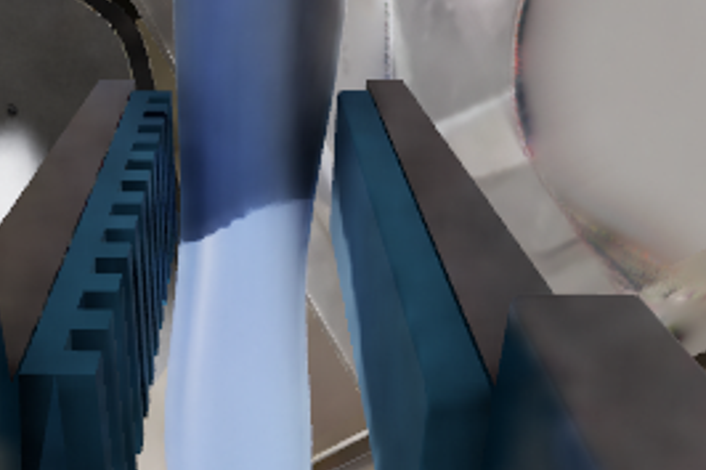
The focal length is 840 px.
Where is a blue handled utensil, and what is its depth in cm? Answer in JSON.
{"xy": [242, 189], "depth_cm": 8.3}
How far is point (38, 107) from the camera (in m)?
0.775
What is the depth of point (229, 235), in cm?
8.5
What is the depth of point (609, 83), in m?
0.279
